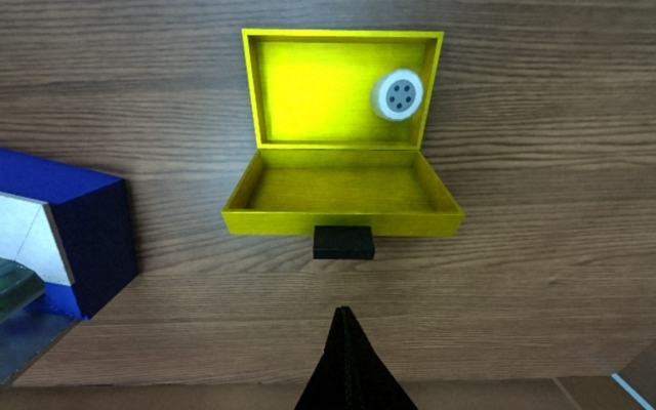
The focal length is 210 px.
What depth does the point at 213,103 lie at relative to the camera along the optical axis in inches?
6.67

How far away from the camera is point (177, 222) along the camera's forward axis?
22.0cm

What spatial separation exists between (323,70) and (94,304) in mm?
294

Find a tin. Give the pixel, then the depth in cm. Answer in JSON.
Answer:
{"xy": [300, 72], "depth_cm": 15.5}

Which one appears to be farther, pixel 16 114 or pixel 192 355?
pixel 192 355

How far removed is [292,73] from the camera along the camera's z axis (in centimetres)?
15.5

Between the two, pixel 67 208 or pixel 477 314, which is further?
pixel 477 314

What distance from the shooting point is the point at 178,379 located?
1.188 feet

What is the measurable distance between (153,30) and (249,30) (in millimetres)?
79

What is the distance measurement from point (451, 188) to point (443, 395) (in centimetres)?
35.9

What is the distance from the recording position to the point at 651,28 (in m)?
0.147

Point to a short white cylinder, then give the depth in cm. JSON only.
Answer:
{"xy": [397, 106], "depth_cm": 13.8}

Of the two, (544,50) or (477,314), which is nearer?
(544,50)

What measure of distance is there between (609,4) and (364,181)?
7.91 inches

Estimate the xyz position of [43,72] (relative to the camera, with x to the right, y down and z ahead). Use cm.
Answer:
(-21.5, -10.1, 16.0)

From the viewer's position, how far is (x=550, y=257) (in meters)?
0.240

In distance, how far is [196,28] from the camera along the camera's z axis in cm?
14.8

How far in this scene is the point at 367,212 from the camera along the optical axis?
10.7 centimetres

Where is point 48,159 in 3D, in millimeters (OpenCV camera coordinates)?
(-251, -41, 190)
